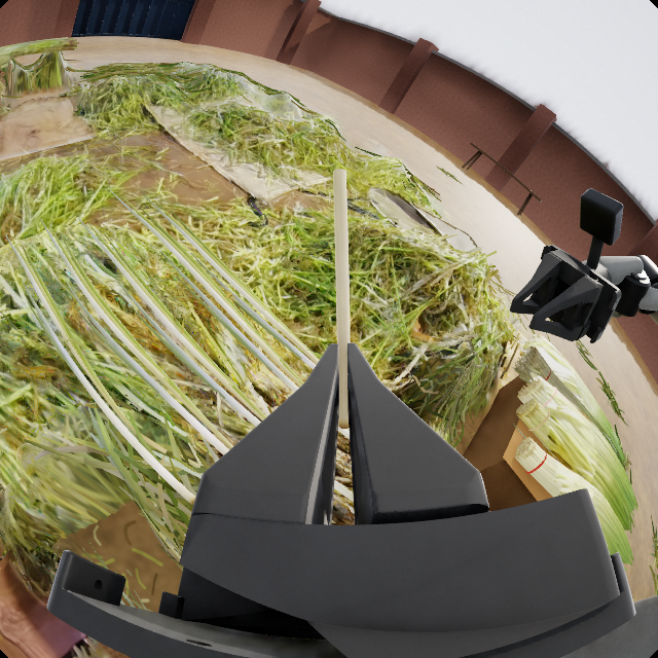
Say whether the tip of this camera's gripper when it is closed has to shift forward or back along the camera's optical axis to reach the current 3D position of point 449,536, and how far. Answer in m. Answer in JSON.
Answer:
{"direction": "back", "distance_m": 0.082}

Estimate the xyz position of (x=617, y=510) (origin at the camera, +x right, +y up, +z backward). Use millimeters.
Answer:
(681, -429, -434)

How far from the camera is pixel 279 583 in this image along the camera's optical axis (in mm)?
35

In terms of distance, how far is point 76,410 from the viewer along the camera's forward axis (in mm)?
230

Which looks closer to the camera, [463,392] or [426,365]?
[426,365]

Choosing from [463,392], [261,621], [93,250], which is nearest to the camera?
[261,621]

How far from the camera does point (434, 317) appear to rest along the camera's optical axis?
0.76 metres

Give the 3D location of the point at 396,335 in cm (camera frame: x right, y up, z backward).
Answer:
(14.5, -1.4, -67.2)

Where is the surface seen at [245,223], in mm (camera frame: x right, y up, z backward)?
(-246, 309, -872)

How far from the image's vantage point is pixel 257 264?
0.73 m

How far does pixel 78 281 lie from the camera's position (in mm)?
256

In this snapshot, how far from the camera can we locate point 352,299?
727 mm

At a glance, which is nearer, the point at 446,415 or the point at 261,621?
the point at 261,621

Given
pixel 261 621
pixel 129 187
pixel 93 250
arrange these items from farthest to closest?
pixel 129 187, pixel 93 250, pixel 261 621

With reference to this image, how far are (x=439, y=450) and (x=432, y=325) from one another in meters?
0.76

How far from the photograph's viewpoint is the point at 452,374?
0.61 m

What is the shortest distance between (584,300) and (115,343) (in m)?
0.43

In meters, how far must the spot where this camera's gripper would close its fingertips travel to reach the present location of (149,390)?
0.22

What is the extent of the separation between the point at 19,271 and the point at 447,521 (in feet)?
1.72

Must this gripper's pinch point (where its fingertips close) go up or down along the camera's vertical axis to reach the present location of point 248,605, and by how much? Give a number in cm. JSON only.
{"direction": "down", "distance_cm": 6.4}

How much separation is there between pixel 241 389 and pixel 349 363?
0.21 meters

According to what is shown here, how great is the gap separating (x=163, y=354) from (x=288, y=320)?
43.4 cm

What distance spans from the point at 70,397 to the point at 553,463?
28.86 inches

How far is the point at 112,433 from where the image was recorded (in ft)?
0.71

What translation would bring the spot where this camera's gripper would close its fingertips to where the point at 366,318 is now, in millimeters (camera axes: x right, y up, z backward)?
(79, 34, -591)

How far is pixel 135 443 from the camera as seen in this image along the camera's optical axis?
21.1 centimetres

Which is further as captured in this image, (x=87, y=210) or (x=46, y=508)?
(x=87, y=210)
